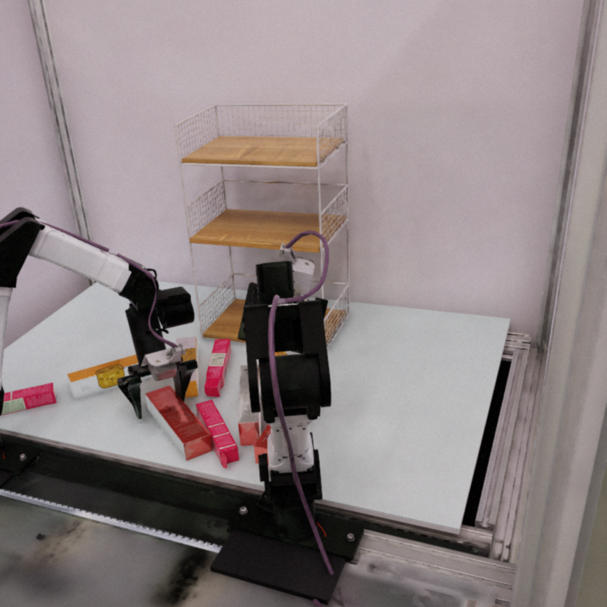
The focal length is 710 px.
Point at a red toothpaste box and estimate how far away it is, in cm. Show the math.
Location: (173, 416)
Opposite edges: (165, 432), (192, 412)
Size in the image = √((192 − 165)² + (432 − 412)²) = 34 px
Actual size ≈ 6.5 cm
Distance from the camera = focal length × actual size ÷ size in the image = 710 × 6.5 ÷ 34 = 135.7 cm
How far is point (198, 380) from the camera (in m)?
1.491
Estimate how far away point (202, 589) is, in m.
1.004
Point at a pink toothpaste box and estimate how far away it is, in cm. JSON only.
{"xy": [228, 447], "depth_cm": 124.2}
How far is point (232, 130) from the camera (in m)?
1.667
